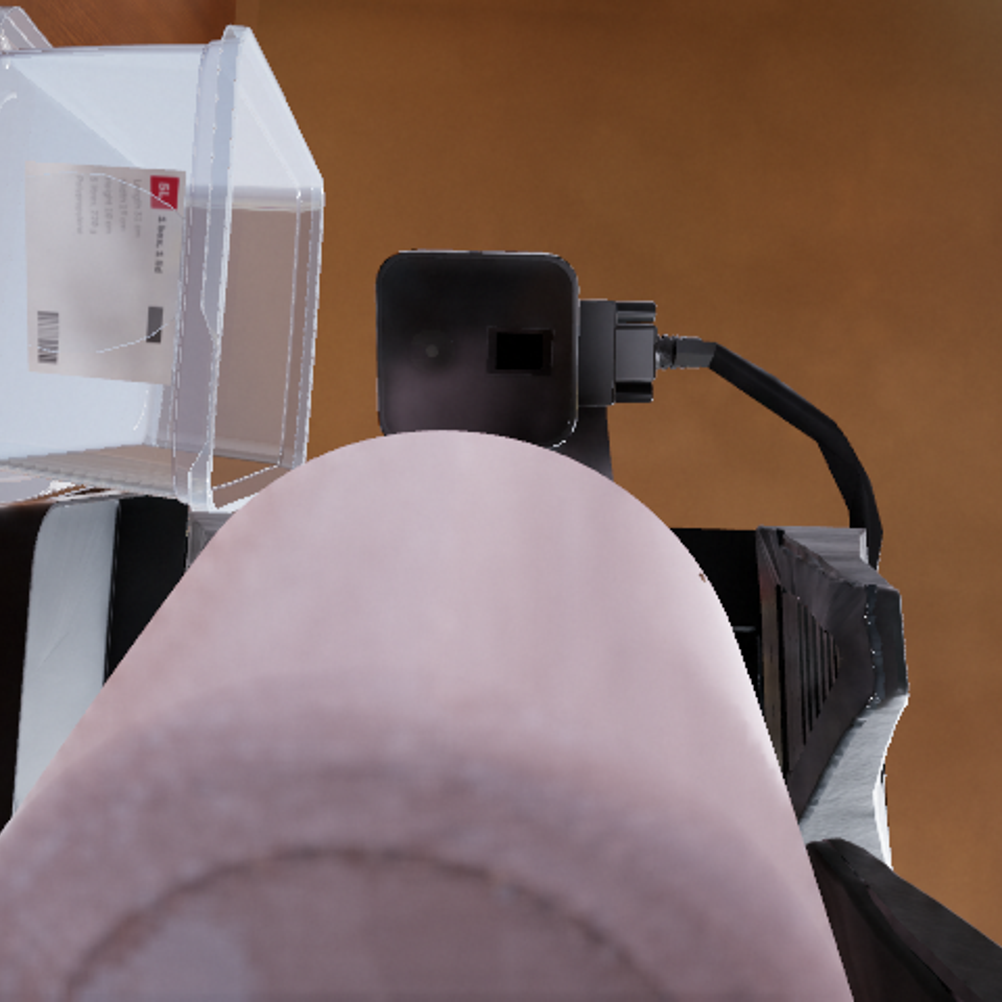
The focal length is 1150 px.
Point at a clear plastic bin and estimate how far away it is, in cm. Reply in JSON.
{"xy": [124, 228], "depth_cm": 41.8}
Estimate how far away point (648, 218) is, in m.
0.896
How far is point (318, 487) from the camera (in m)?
0.120
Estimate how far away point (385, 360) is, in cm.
24.7
